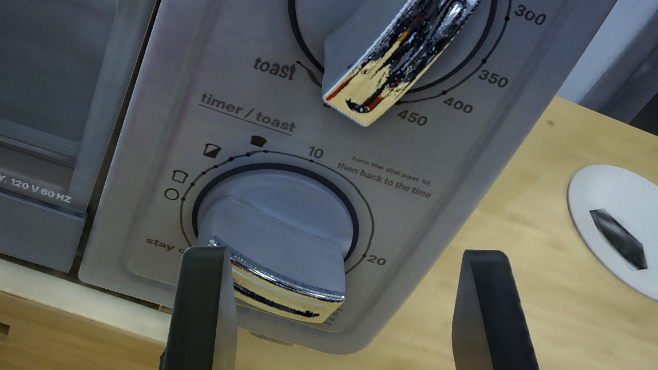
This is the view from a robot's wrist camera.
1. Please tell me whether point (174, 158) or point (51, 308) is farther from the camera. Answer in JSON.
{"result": "point (51, 308)"}
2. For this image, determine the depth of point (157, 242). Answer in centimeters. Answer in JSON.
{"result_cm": 18.8}
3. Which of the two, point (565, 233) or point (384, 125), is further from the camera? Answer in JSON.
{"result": "point (565, 233)"}
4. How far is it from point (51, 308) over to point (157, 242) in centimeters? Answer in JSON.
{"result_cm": 3.6}
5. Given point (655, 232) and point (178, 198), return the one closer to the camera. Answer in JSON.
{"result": "point (178, 198)"}
